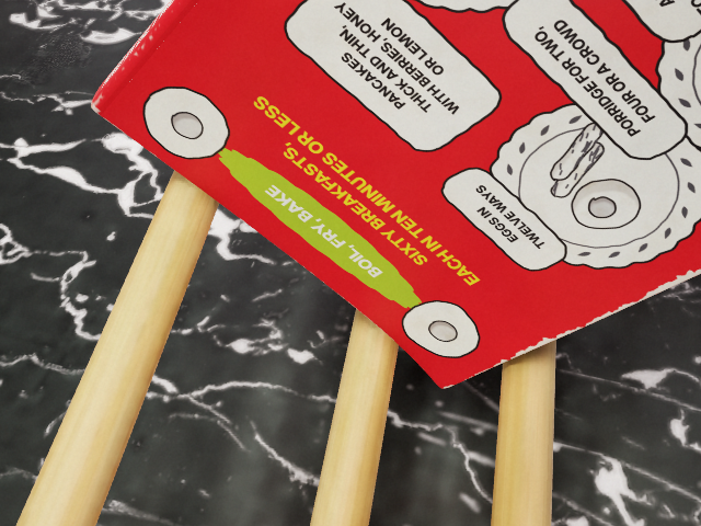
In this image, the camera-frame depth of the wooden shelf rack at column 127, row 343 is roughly 19.2 cm.
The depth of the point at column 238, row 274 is 32.5 cm.
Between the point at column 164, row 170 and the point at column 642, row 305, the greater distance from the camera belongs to the point at column 164, row 170.
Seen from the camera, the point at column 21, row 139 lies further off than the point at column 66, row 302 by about 6.6 cm.
